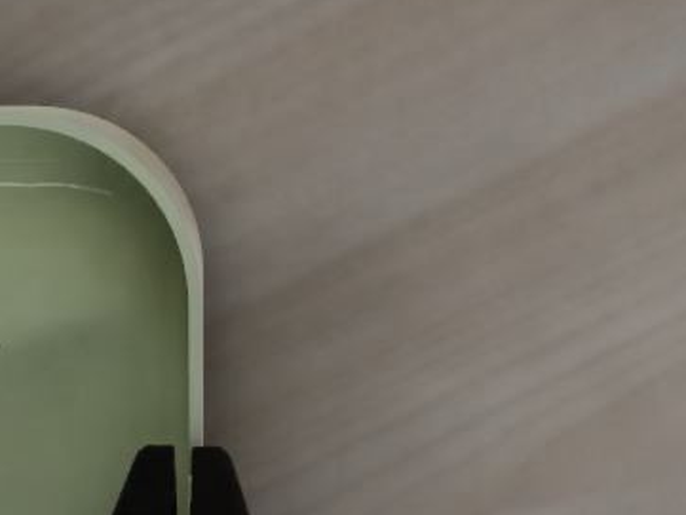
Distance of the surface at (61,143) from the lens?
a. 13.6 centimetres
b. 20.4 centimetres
a.
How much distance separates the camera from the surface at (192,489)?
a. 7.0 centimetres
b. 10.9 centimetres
b.
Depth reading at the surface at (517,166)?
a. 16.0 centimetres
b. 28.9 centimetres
a.
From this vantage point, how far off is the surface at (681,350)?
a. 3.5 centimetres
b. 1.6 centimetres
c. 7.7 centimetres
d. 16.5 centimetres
d.
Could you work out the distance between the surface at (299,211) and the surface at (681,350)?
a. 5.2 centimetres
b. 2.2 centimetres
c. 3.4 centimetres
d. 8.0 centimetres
a.
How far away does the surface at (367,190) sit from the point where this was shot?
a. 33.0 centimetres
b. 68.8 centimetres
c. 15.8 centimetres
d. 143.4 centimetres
c.
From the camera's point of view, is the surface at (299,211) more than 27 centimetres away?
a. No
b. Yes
a.
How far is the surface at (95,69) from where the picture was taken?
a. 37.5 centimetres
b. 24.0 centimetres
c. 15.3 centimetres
c.
